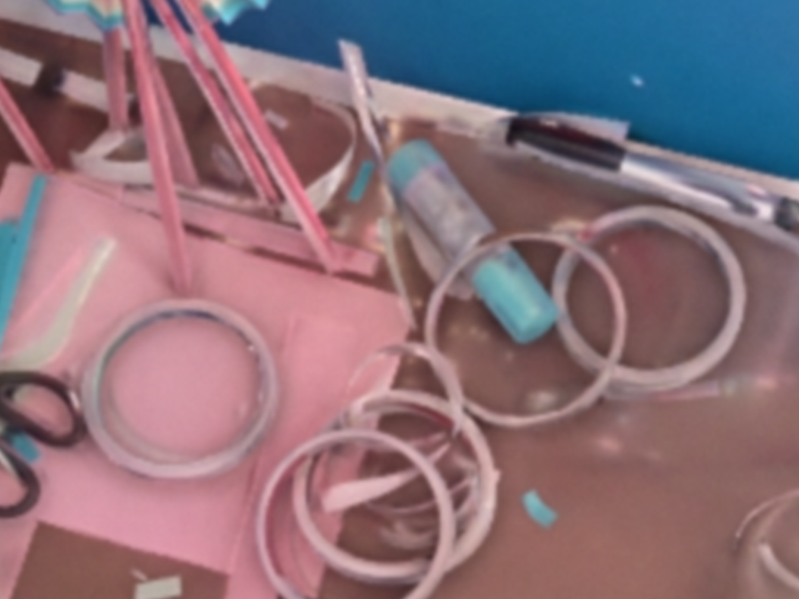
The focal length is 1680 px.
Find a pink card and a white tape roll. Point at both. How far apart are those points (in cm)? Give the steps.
Pink card: pixel (307, 307), depth ~ 79.0 cm
White tape roll: pixel (329, 438), depth ~ 74.1 cm
Gap in the image plane ~ 6.7 cm
Depth gap = 79.0 - 74.1 = 4.9 cm
Total distance = sqrt(gap in the image plane**2 + depth gap**2) = sqrt(6.7**2 + 4.9**2) = 8.3 cm
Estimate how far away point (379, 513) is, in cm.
76.6
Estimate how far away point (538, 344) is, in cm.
78.7
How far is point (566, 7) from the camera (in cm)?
71.8
